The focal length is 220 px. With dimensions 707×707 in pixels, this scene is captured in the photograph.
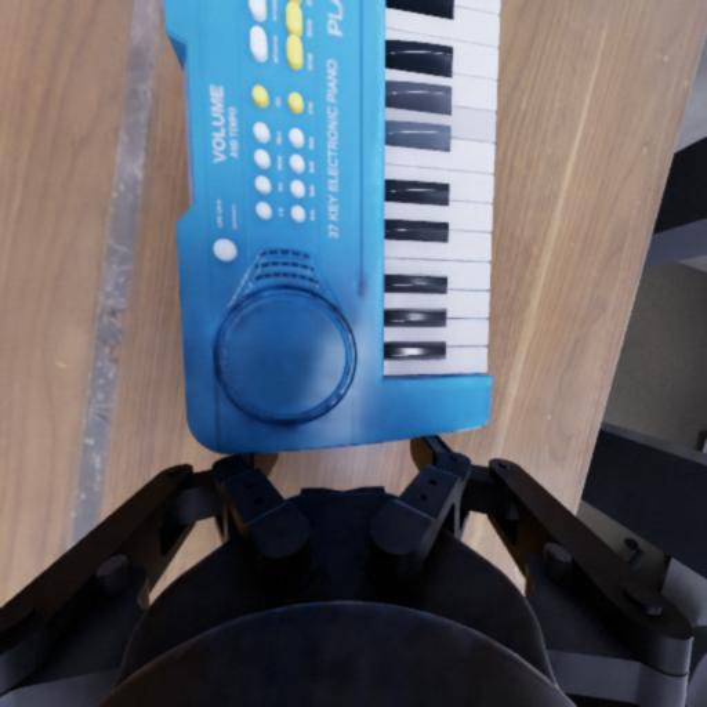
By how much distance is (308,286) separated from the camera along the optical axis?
106 mm

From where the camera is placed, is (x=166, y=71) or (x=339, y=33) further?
(x=166, y=71)

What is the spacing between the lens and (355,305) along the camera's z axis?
0.361ft

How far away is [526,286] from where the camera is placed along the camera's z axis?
211 millimetres

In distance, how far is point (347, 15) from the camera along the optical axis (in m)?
0.101

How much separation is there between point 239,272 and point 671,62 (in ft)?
1.465

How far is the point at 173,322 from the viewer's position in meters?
0.176

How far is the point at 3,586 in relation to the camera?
17.6 centimetres

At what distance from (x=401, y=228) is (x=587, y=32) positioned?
0.305 metres

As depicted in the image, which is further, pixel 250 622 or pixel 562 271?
pixel 562 271

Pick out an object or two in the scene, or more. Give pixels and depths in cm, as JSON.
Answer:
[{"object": "blue toy piano", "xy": [327, 315], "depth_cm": 10.8}]

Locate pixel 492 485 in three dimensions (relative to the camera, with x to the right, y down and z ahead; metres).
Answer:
(0.056, 0.054, 0.090)

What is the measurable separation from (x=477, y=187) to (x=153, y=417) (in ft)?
0.919

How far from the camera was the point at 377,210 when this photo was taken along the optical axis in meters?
0.109

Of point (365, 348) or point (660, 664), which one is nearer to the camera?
point (660, 664)

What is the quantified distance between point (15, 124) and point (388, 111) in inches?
10.21

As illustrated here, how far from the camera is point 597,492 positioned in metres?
0.401

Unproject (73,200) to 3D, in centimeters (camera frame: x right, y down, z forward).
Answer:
(-20.5, -11.2, 16.2)
